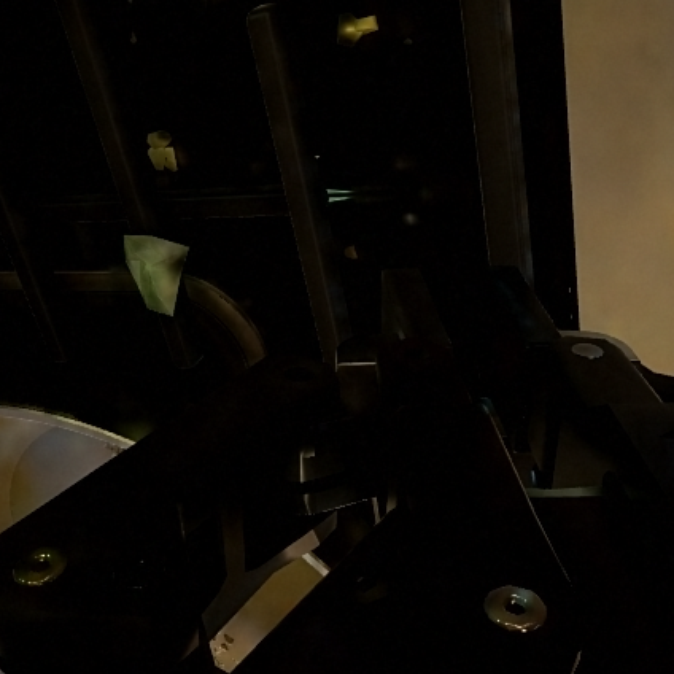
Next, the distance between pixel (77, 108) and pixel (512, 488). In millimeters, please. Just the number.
271
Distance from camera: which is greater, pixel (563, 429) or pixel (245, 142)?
pixel (245, 142)
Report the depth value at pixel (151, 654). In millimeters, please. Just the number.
80
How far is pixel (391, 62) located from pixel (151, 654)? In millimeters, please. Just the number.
216
